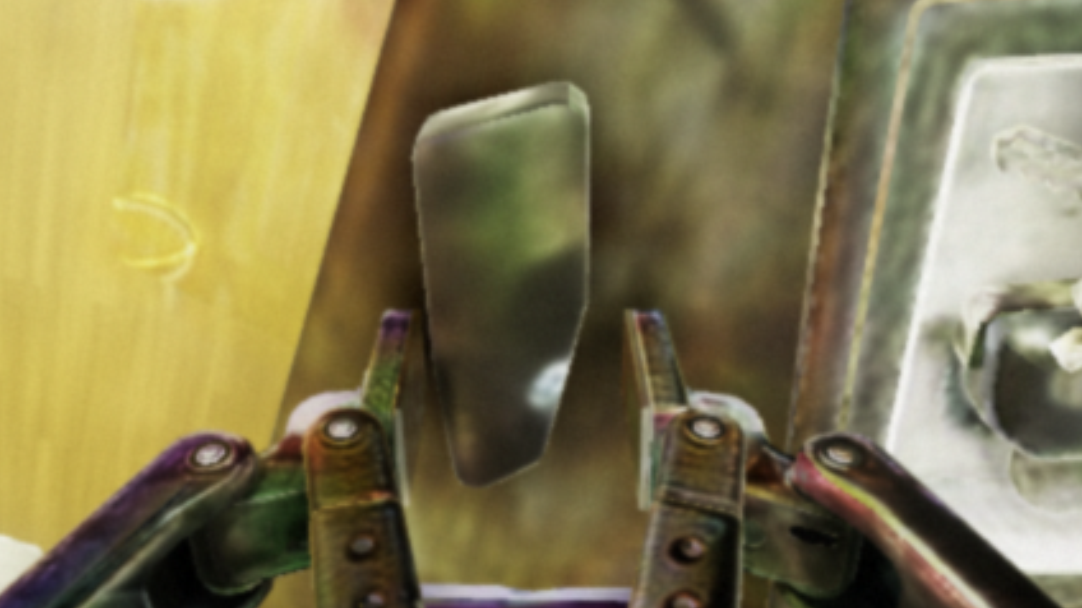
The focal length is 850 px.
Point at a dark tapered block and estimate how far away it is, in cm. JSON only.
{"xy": [529, 152], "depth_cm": 14.1}
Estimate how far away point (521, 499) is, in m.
0.205
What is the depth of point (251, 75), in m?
0.935
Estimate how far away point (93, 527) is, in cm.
11.0
